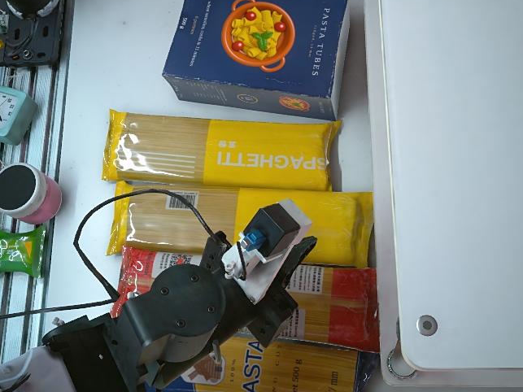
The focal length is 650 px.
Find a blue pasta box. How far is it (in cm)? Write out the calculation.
Position in the image: (245, 52)
Edge pixels: (174, 33), (344, 56)
Size in pixels = √((344 − 174)² + (56 − 33)²) = 172 px
Real size ≈ 20.4 cm
Depth = focal length × real size / size in pixels = 650 × 20.4 / 172 = 77.1 cm
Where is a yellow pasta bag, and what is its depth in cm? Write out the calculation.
Position in the image: (282, 153)
Edge pixels: (105, 145), (329, 155)
Size in pixels = √((329 − 105)² + (155 − 145)²) = 224 px
Real size ≈ 26.7 cm
Depth = focal length × real size / size in pixels = 650 × 26.7 / 224 = 77.5 cm
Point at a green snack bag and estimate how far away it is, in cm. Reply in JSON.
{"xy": [23, 251], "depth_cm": 75.2}
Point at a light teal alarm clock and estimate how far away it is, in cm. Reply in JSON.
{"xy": [15, 107], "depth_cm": 80.8}
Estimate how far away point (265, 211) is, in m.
0.515
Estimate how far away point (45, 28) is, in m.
0.862
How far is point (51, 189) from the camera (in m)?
0.760
